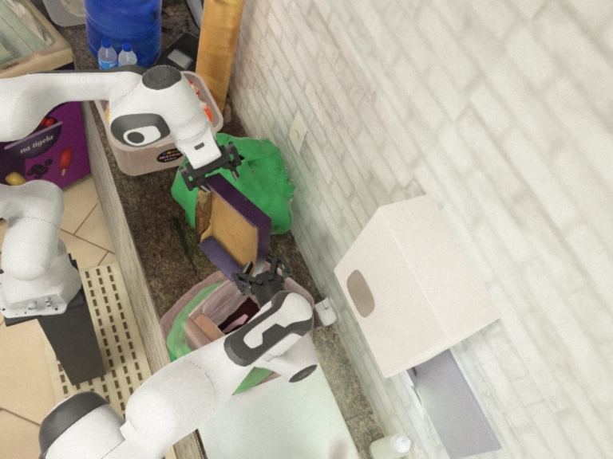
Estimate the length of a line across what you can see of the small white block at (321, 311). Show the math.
Actual size ≈ 9.0 cm
Edges: (317, 301), (327, 326)
Apparent size = √((327 − 317)² + (326 − 301)²) = 27 px
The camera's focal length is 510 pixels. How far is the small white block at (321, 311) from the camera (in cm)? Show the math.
Distance from the camera = focal length × actual size ÷ apparent size = 510 × 9.0 ÷ 27 = 170.0 cm
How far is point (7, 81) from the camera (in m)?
0.922
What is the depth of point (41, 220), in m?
1.188
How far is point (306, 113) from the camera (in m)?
1.494
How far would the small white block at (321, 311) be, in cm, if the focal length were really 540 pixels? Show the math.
Distance from the camera = focal length × actual size ÷ apparent size = 540 × 9.0 ÷ 27 = 180.0 cm
